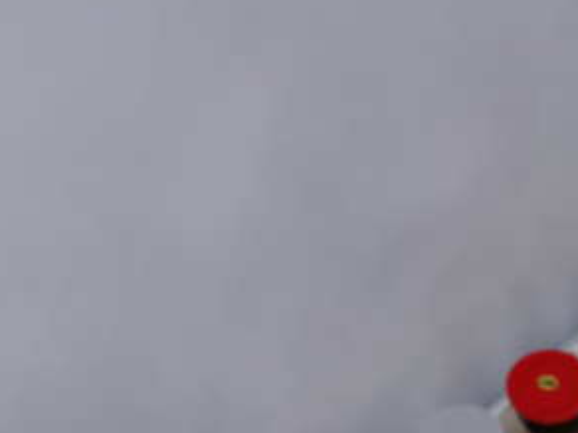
1. Estimate depth: the spot at (6, 335). Answer in mm. Leave out the unit.
511
2. Tell me how far into the scene the spot at (224, 254) sits, measured from the camera. Answer in mm. Leave out the unit.
576
3. What's the difference between how far the spot at (521, 127) is and how far the spot at (311, 26) is from the camera (mm)? Leave out the unit.
149
4. Now find how far the spot at (480, 416) is from the spot at (353, 246). Answer in mm. Leave out the unit.
165
5. the camera and the spot at (278, 269) less than 1000 millimeters apart? (yes/no)
yes
6. How far away does the spot at (480, 416) sit from the point where this was shot (mm)? Leave out the unit.
640
7. In this picture, how far from the camera is the spot at (353, 246) (mm)? Leave out the unit.
640
